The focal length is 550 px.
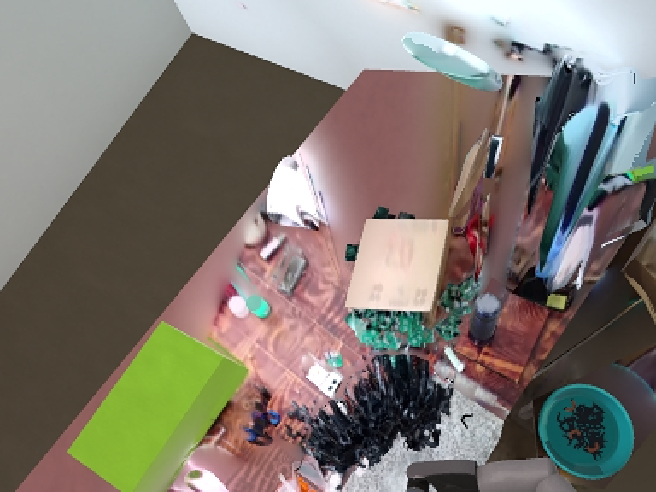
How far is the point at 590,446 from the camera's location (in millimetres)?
1867

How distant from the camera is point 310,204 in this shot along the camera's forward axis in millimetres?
2099

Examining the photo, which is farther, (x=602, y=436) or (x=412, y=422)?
(x=602, y=436)

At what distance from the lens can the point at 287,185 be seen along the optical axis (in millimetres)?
2145

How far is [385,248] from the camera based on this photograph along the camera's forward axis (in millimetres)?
1755

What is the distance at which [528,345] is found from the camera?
177.2 centimetres

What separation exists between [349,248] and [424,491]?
0.88 metres

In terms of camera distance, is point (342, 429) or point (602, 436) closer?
point (342, 429)

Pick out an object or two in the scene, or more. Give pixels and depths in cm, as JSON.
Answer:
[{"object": "cardboard box", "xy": [393, 282], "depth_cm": 170.9}, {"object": "teal basin", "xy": [624, 446], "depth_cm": 179.6}, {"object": "wooden board", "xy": [508, 363], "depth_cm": 176.4}, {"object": "speckled slab", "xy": [479, 434], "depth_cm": 168.3}]

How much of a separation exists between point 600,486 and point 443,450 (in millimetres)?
619

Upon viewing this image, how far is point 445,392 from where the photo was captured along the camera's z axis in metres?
1.75

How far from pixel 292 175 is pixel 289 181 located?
0.03 meters

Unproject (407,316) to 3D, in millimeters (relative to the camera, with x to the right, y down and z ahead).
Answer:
(271, 242, 1858)

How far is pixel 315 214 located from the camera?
81.87 inches

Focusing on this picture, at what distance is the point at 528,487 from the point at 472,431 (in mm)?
365

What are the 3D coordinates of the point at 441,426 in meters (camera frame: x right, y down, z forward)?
(0.358, 0.568, 1.715)

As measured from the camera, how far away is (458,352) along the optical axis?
1812mm

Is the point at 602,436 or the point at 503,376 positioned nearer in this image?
the point at 503,376
